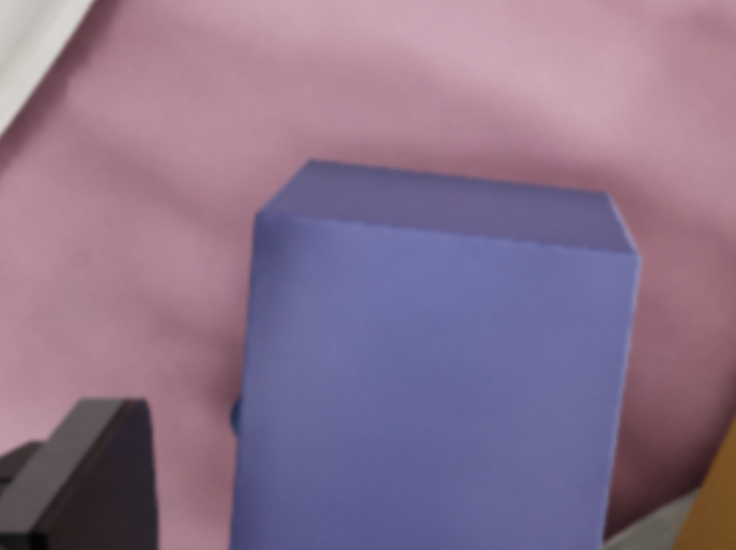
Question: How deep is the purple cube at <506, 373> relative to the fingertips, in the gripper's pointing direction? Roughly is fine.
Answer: 8 centimetres.

